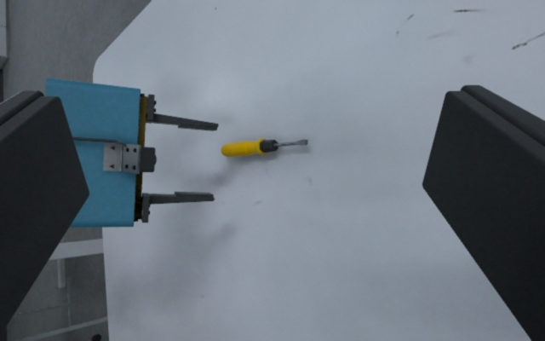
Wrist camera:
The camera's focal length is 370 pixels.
What distance separates the yellow screwdriver handle from the camera?
Approx. 45.7cm
The yellow screwdriver handle left of the gripper? True or false?
True
Tell me how far the end effector's fingertips are from the screwdriver shaft.
Approx. 34.8cm
Does the surface at <449, 61> lie closer than 10cm to the tips of the claw? True or false?
False
Looking at this frame, should the TCP go left to align with the surface at <483, 32>? True or false?
False
Which side of the fingers is the surface at <509, 70> on, and how far over?
18.7cm to the right
In the wrist cam, what up/down offset separates the end effector's pointing axis from the yellow screwdriver handle?
18.3cm down
if the hand moves 10cm straight ahead, does it still fall short of the surface at <509, 70>
True or false?
True
